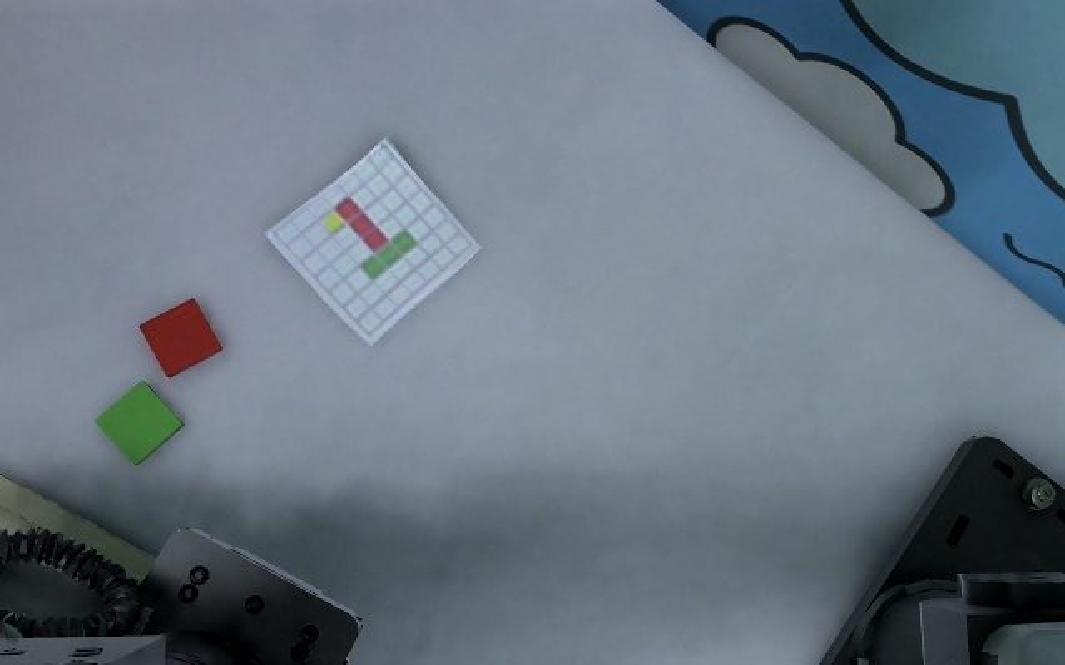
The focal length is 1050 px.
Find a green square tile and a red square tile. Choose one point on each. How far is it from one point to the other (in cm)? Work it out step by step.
Green square tile: pixel (123, 426), depth ≈ 42.9 cm
Red square tile: pixel (178, 344), depth ≈ 43.8 cm
Difference in the image plane ≈ 3.9 cm
Depth difference = 43.8 - 42.9 = 0.9 cm
Distance = √(difference in the image plane² + depth difference²) = √(3.9² + 0.9²) = 4.0 cm
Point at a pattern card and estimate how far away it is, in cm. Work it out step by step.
Location: (366, 271)
Edges: (316, 291), (432, 192)
Span in the image = √((432 - 316)² + (291 - 192)²) = 153 px
Real span ≈ 6.7 cm
Distance from the camera = focal length · real span / span in the image = 1050 · 6.7 / 153 = 46.0 cm
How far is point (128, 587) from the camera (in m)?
0.297
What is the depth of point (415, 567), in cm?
43.9
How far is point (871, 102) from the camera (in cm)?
45.6
